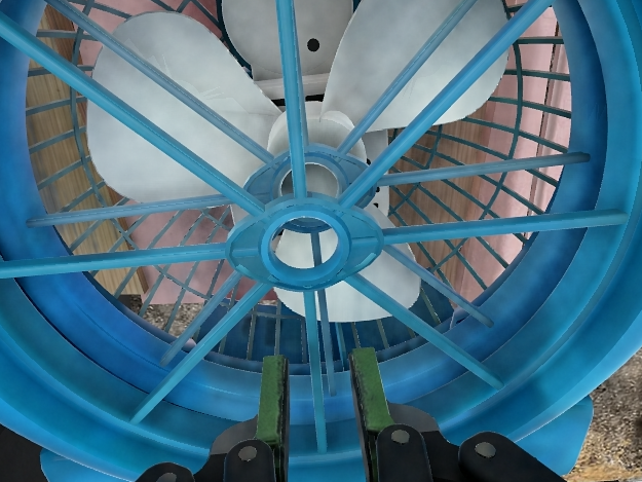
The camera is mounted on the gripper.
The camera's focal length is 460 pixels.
- Estimate the camera's range to pixel <480, 153>.
A) 310 mm
B) 615 mm
- A) 310 mm
- Is the camera more than 80 mm away from pixel <79, 418>?
A) Yes
B) No
- A) Yes
- Pixel <270, 211> vs pixel <143, 367>, which is nearer the lens?
A) pixel <143, 367>
B) pixel <270, 211>
- B) pixel <270, 211>
- For pixel <76, 366> and pixel <508, 223>, which is farther from the camera?
A) pixel <76, 366>
B) pixel <508, 223>
- A) pixel <76, 366>
- Pixel <343, 184> is how far from the camera?
A) 338 mm
B) 677 mm
C) 168 mm
- C) 168 mm
